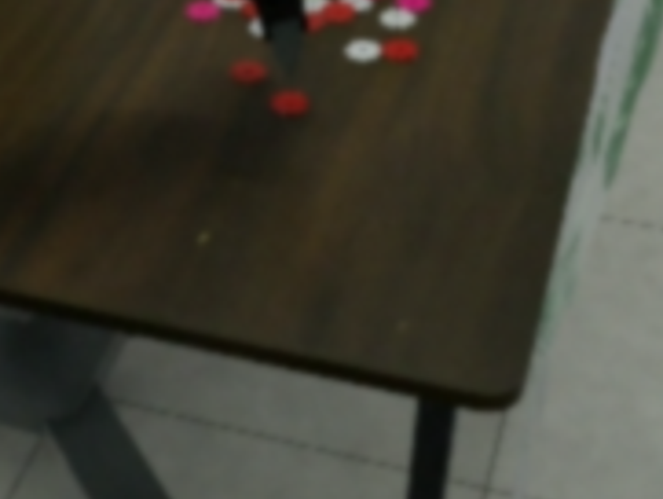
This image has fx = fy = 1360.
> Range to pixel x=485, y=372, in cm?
95.6 cm
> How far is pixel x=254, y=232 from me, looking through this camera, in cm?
106.1 cm
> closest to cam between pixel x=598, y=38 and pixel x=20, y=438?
pixel x=598, y=38
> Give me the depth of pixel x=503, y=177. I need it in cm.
111.9 cm
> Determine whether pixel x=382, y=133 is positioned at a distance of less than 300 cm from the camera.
yes
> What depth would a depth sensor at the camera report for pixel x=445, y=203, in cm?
109.3 cm
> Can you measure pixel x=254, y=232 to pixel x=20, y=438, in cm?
91.7 cm
